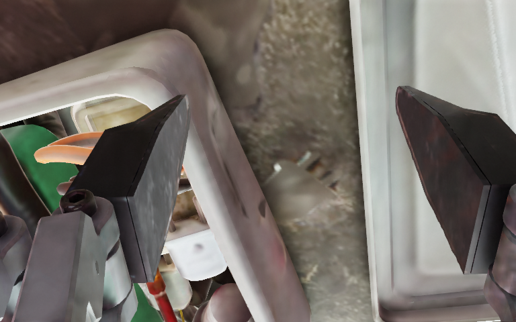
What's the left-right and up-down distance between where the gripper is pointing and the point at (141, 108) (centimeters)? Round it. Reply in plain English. 7 centimetres to the left and 4 centimetres down in the gripper's frame.
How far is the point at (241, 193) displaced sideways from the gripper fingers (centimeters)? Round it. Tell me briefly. Something like 2 centimetres to the left.
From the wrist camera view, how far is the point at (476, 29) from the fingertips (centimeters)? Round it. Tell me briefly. That's about 13 centimetres.
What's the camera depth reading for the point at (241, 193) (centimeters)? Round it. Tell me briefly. Maybe 25 centimetres.
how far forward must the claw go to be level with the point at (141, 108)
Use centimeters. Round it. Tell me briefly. 8 centimetres more.
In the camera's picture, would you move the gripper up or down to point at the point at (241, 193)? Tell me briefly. The answer is down.
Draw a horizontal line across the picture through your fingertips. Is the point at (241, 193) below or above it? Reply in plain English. In the picture, the point at (241, 193) is below the fingertips.
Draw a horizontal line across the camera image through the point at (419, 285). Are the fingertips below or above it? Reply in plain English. The fingertips appear above the point at (419, 285) in the camera image.
